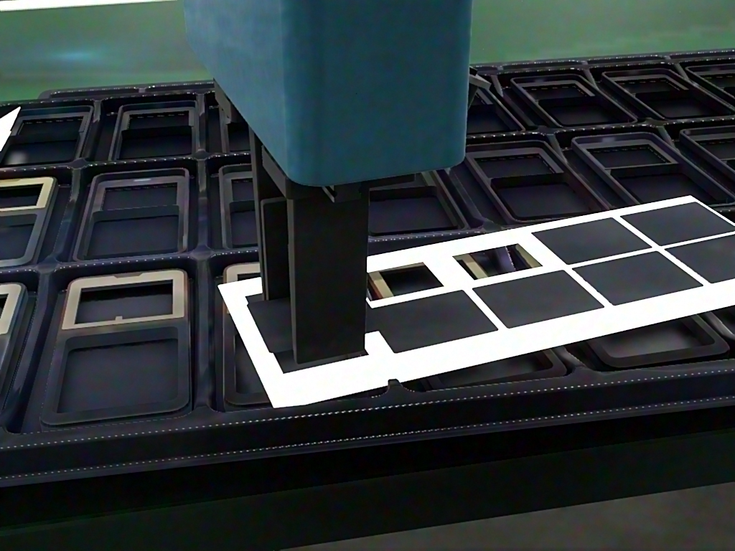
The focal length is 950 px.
The image puts the dark grey tile at (636, 271) at a depth of 380 mm.
The image puts pixel (276, 347) at a depth of 314 mm.
The image puts pixel (326, 328) at a depth of 306 mm.
The image puts pixel (631, 501) at a depth of 1609 mm.
The image puts pixel (702, 115) at a depth of 565 mm.
